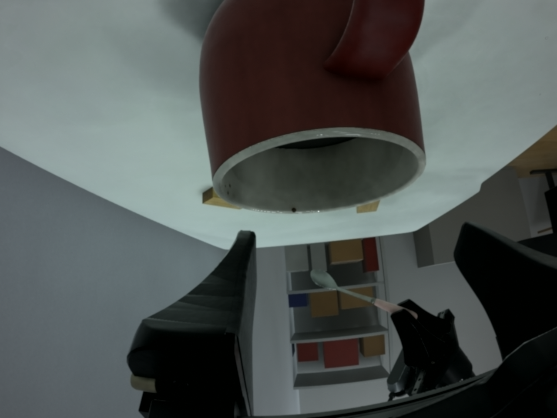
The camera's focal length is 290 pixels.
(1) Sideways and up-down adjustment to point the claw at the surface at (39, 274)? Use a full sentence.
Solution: In the plane at right angles to the fingers, the tool must move to align with the surface at (39, 274) by 29.0 cm to the left and 9.7 cm down.
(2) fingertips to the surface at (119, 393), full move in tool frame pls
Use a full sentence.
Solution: In the end effector's own frame, reaching the surface at (119, 393) takes a move of 26.1 cm to the left, 30.4 cm down and 6.7 cm forward.
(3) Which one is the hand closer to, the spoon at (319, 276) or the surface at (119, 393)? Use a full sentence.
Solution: Between the spoon at (319, 276) and the surface at (119, 393), the end effector is closest to the spoon at (319, 276).
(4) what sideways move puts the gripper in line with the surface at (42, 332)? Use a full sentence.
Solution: Relative to the jaws, the side-to-side position of the surface at (42, 332) is 28.8 cm to the left.
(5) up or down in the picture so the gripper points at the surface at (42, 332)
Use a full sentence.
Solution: Going by the hand-eye camera, the hand must shift toward the surface at (42, 332) down.
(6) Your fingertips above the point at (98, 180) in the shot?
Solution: No.
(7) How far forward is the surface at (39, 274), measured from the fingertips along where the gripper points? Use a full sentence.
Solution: Measured along the approach axis, the fingertips are short of the surface at (39, 274) by 8.6 cm.
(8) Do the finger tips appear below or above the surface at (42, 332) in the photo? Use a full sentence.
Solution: In the photo, the finger tips are above the surface at (42, 332).
